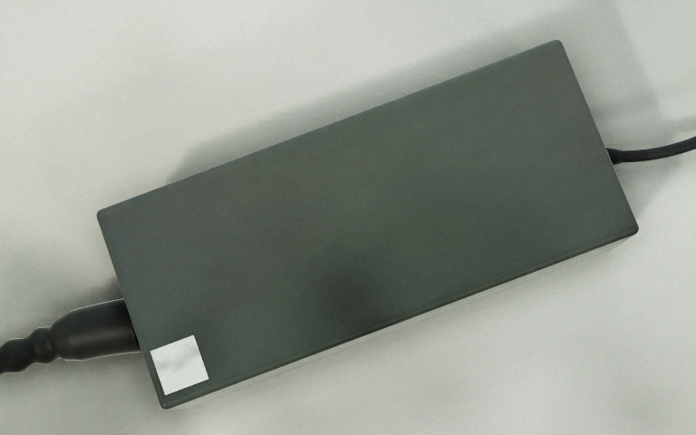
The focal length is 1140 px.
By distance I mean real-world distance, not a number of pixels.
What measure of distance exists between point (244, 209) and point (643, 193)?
0.324ft

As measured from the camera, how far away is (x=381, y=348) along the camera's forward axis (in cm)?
27.5

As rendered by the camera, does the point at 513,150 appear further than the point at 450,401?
No

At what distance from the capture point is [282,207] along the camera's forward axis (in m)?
0.249

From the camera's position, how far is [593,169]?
9.73 inches

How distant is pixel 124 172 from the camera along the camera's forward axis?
285 mm

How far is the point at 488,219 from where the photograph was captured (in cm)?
24.7

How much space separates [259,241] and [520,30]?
0.089 meters

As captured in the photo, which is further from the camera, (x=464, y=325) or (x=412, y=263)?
(x=464, y=325)

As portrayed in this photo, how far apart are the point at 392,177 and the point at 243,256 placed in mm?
37

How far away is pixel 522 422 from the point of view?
27.1 cm

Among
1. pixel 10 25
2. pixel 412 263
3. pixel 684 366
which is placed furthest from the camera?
pixel 10 25

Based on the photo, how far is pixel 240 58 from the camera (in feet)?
0.945

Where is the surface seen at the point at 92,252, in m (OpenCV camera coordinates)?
(-0.063, 0.009, 0.282)

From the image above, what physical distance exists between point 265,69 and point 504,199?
75 mm

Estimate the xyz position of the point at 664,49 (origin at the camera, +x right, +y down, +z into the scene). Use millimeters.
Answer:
(78, -42, 283)

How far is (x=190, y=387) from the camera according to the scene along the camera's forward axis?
24.5cm
